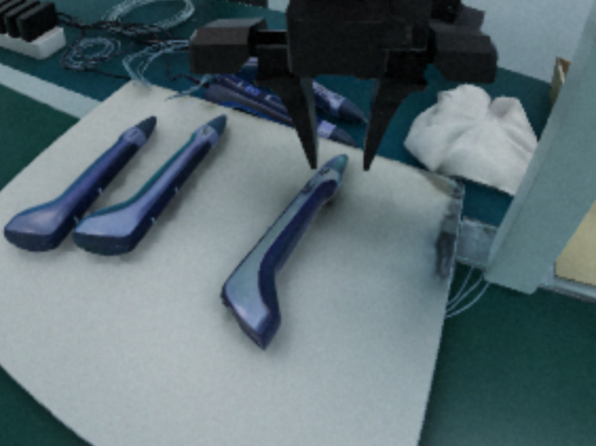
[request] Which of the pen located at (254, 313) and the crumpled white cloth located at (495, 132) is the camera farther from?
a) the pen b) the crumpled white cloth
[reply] b) the crumpled white cloth
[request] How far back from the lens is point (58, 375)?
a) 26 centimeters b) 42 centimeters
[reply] a) 26 centimeters
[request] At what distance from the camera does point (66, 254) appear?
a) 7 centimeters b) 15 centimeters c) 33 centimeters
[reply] c) 33 centimeters
